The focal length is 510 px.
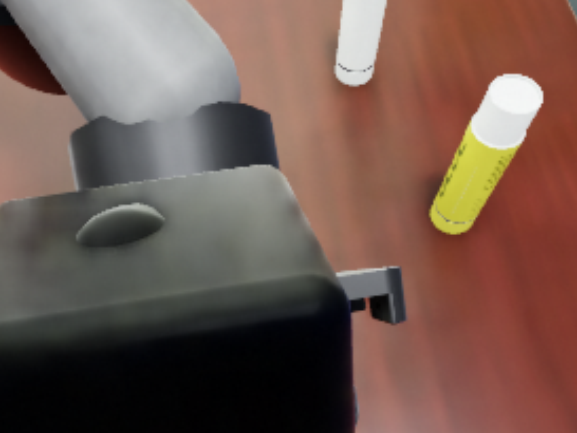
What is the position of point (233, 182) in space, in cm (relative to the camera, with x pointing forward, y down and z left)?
(6.7, -0.3, 0.7)

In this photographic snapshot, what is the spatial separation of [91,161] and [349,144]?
0.224 metres

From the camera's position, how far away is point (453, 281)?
27.8 centimetres

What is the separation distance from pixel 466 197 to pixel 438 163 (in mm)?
60

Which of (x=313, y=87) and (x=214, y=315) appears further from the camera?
(x=313, y=87)

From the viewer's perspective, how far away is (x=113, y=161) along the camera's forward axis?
0.405ft

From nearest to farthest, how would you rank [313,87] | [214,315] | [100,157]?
[214,315] → [100,157] → [313,87]

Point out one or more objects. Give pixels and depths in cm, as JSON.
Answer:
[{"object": "yellow glue stick", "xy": [497, 134], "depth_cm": 23.5}]

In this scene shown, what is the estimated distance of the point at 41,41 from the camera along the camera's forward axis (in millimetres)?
123

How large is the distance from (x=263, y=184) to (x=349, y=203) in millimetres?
245

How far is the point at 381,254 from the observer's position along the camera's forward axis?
287 mm

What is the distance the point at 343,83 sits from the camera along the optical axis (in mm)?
363

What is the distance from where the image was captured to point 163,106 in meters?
0.122

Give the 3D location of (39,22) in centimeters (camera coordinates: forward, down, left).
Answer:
(12.0, -3.9, 5.3)

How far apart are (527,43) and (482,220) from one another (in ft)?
0.506

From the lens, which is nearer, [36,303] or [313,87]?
[36,303]

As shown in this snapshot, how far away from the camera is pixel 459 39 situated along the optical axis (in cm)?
38.8

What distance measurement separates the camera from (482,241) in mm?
293
